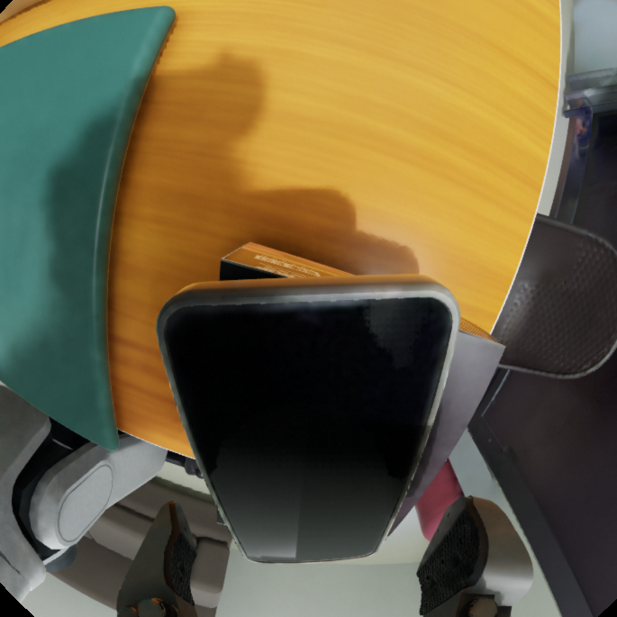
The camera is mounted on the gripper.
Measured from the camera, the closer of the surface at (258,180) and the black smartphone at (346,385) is the black smartphone at (346,385).
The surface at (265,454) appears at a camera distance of 8.4 cm.
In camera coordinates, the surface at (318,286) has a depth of 6.4 cm.
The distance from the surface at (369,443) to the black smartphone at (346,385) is 2.6 cm.
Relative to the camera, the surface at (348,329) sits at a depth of 6.7 cm.
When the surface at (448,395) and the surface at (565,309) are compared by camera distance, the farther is the surface at (565,309).
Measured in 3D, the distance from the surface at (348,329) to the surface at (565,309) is 71.5 cm.
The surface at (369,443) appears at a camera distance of 8.3 cm.
